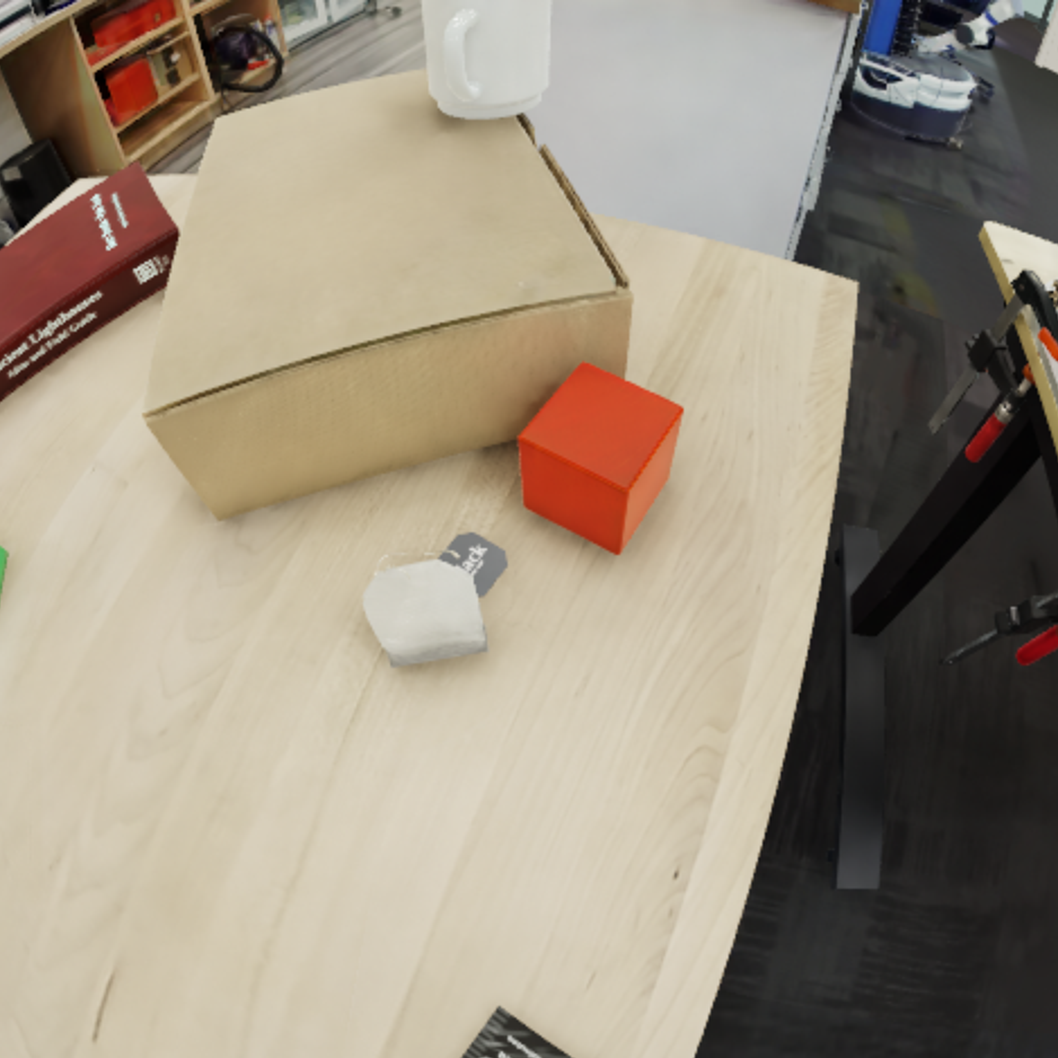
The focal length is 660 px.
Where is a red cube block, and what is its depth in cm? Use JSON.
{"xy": [621, 456], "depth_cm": 25.6}
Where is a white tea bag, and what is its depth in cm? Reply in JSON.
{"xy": [418, 612], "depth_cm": 23.8}
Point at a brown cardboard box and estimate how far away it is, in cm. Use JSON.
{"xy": [280, 344], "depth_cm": 24.1}
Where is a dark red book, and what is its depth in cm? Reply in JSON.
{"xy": [43, 289], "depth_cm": 34.5}
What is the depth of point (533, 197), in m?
0.30
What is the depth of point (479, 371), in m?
0.28
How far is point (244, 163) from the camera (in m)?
0.33
